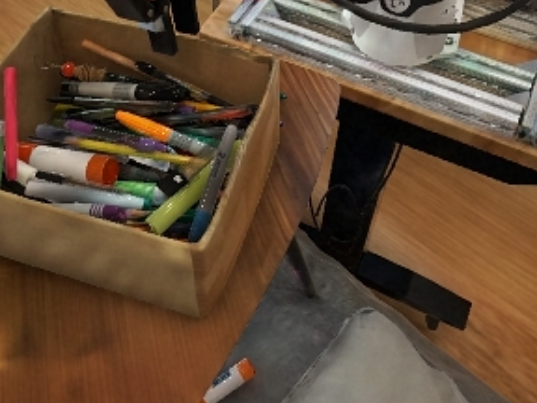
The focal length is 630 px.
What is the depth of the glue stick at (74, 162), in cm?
56.1
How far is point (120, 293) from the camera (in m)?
0.52
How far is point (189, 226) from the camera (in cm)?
52.4
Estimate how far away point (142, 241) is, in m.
0.44
